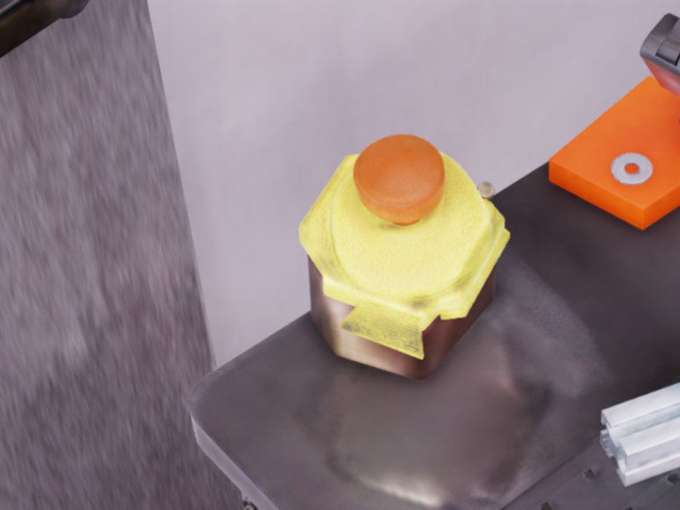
Query: What's farther from the viewpoint: the metal washer at (632, 158) or the point at (49, 375)?
Result: the point at (49, 375)
Query: Let me know the depth of the orange block at (649, 111).
Result: 3.7 ft
Query: Which has the lower depth value, the point at (177, 443) or the point at (60, 68)?
Result: the point at (60, 68)
Query: Work out which of the point at (389, 92) and the emergency stop button at (384, 223) is closer to the camera.
Result: the emergency stop button at (384, 223)
Query: camera to the point at (154, 59) distance pls
Result: 4.0 ft
Query: Work out which of the point at (66, 121) and the point at (226, 339) is closer to the camera.
Result: the point at (66, 121)
